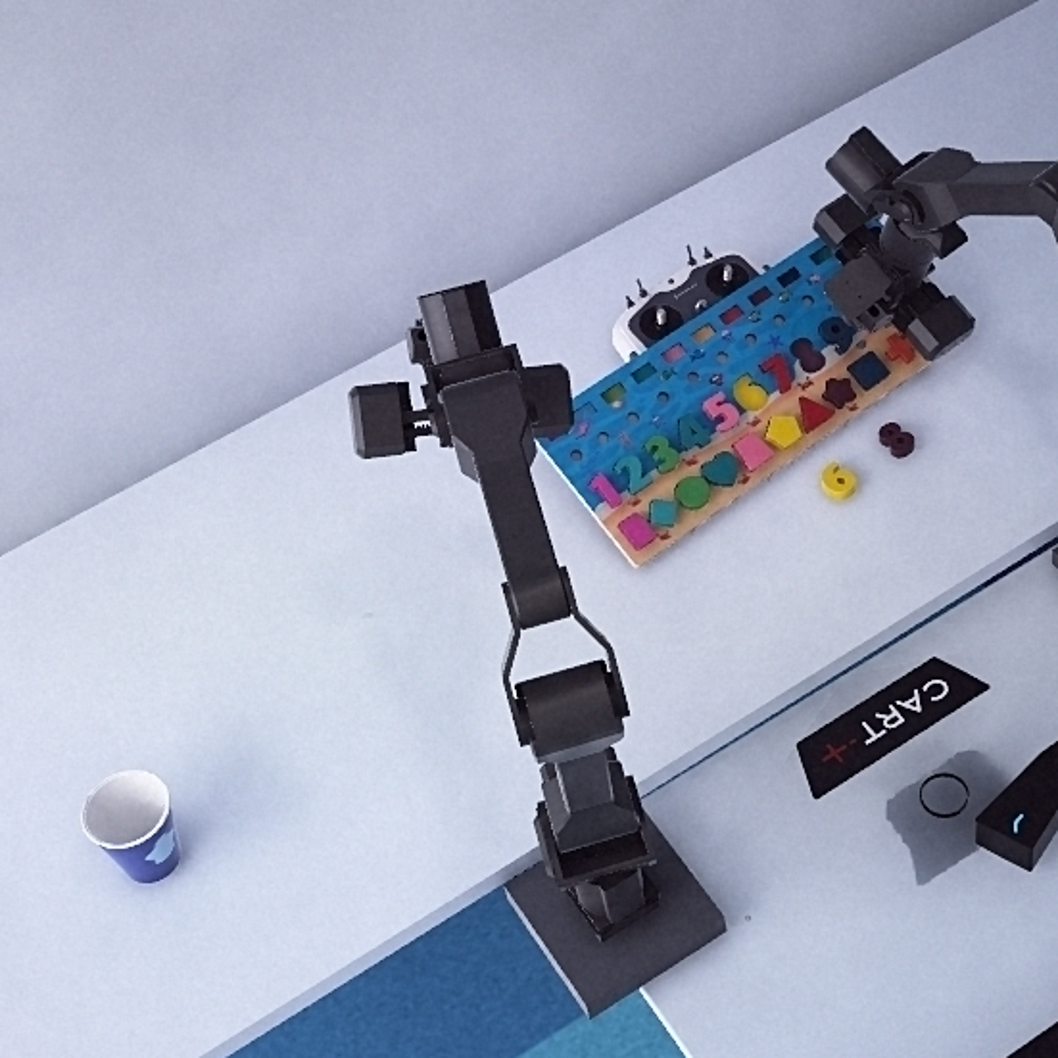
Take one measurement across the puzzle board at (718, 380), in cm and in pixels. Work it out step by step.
True size ≈ 17.7 cm
Endpoints: (681, 326), (779, 468)
Size in the image = √((779 − 681)² + (468 − 326)²) = 173 px
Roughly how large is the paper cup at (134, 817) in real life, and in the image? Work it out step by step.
True size ≈ 10.0 cm
Endpoints: (99, 782), (178, 861)
Size in the image = √((178 − 99)² + (861 − 782)²) = 112 px
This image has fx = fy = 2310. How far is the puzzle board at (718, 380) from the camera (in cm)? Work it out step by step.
Distance from the camera = focal length × true size / size in the image = 2310 × 17.7 / 173 = 236.3 cm
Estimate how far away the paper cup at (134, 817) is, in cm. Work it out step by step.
Distance from the camera = focal length × true size / size in the image = 2310 × 10.0 / 112 = 206.2 cm
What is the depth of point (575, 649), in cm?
215.7
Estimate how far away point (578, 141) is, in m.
2.46
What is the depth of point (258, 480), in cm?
232.1
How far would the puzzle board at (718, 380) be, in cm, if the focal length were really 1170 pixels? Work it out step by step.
Distance from the camera = focal length × true size / size in the image = 1170 × 17.7 / 173 = 119.7 cm
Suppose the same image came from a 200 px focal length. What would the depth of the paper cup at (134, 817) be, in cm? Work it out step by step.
Distance from the camera = focal length × true size / size in the image = 200 × 10.0 / 112 = 17.9 cm
